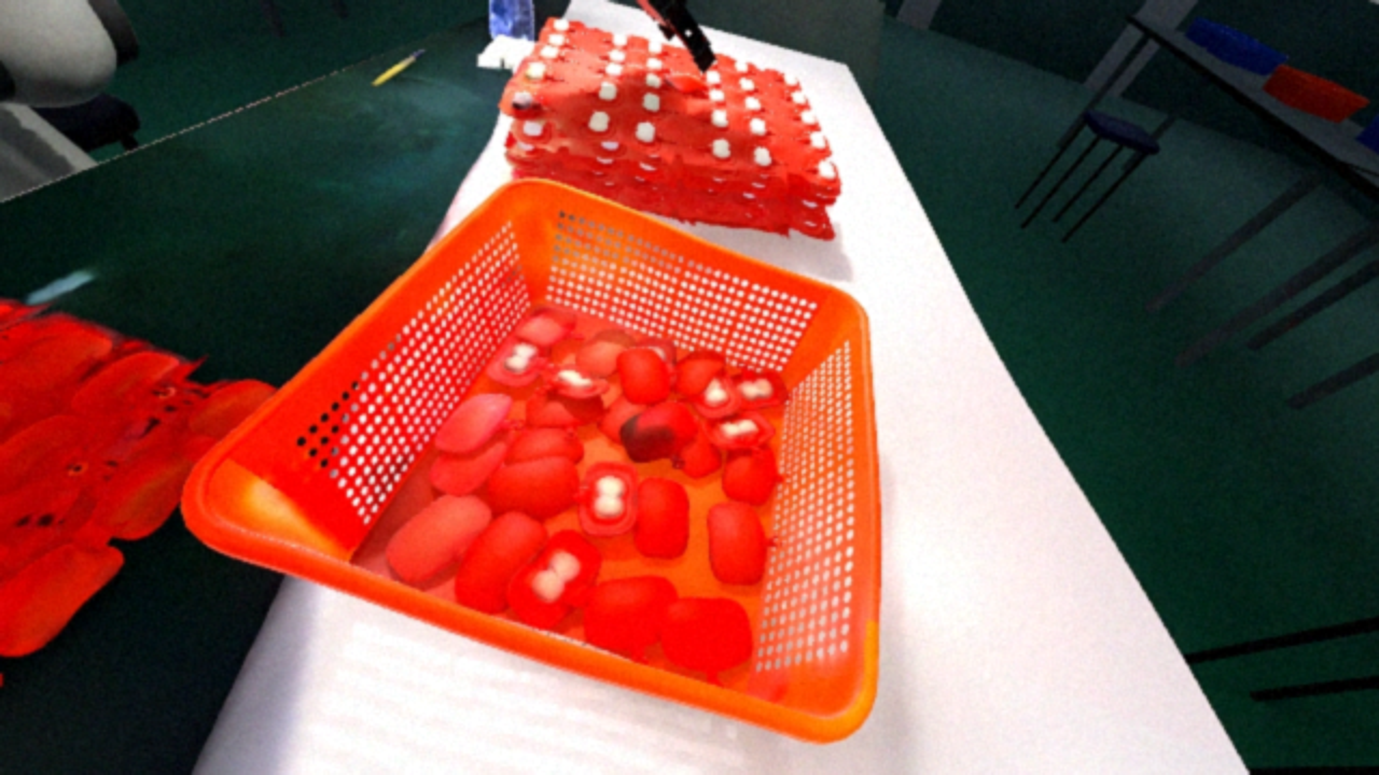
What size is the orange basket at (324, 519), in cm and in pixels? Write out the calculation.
Physical size ≈ 27.6 cm
Opposite edges: (327, 346), (880, 538)
Size in pixels = sqrt((880 - 327)^2 + (538 - 346)^2) = 585 px
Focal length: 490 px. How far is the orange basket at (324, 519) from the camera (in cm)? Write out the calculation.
Distance from the camera = focal length * physical size / size in pixels = 490 * 27.6 / 585 = 23.1 cm
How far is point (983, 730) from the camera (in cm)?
27.8
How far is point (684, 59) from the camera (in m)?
0.597
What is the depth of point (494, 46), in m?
0.724
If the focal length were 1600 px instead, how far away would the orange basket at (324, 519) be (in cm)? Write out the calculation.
Distance from the camera = focal length * physical size / size in pixels = 1600 * 27.6 / 585 = 75.5 cm
